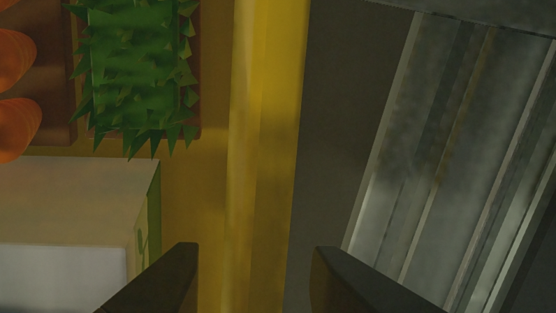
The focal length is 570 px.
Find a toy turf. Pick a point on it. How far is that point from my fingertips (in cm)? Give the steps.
Where the fingertips would meet: pixel (254, 269), depth ~ 11.2 cm
Toy turf: pixel (130, 80), depth ~ 12.9 cm
Forward = object depth - fingertip depth = 12.9 - 11.2 = 1.7 cm
Right of the fingertips ~ -2.6 cm
Down from the fingertips ~ -4.1 cm
Distance = sqrt(forward**2 + right**2 + down**2) = sqrt(1.7**2 + (-2.6)**2 + (-4.1)**2) = 5.1 cm
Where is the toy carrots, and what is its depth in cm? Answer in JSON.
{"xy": [38, 41], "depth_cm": 14.1}
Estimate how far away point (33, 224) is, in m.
0.116
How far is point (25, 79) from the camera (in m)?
0.144
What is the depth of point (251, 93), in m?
0.072
